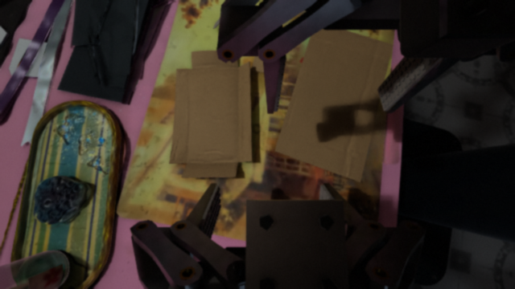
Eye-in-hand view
Input: find the forward offset of the flat brown cardboard sheet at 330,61 from the fingertips along the approach axis
Write numbers in words.
Output: Fifteen centimetres
Input: find the forward offset of the point at 113,248 from the fingertips along the approach axis
Write numbers in words.
Output: Five centimetres
Input: find the forward offset of the brown cardboard box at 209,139 from the fingertips along the approach axis
Write numbers in words.
Output: Ten centimetres
Input: find the forward offset of the silver ribbon strip at 44,75 from the fingertips along the approach axis
Write numbers in words.
Output: Fourteen centimetres
Input: find the forward offset of the dark card at 114,53 from the fingertips along the approach axis
Write numbers in words.
Output: Fourteen centimetres
Input: find the forward offset of the point at 87,250 from the fingertips along the approach axis
Write numbers in words.
Output: Four centimetres
Input: What's the move from fingertips to the point at 151,14, per gripper axis? Write numbers in words.
Output: Left seventeen centimetres; up twenty centimetres; forward eighteen centimetres
Input: Left or right of the claw is the dark card at 114,53?
Output: Left
